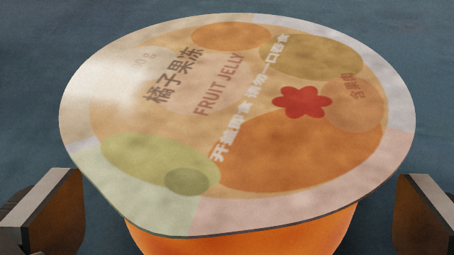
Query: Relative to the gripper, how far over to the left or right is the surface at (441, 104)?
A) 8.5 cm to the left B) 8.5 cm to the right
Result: B
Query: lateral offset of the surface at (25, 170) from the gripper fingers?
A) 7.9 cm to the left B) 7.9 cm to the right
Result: A
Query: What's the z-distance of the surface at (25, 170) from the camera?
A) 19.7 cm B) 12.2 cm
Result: A
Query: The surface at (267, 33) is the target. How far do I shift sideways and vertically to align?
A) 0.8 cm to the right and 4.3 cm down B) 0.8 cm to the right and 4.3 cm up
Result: B
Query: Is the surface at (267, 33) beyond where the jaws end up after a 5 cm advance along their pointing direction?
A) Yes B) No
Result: B
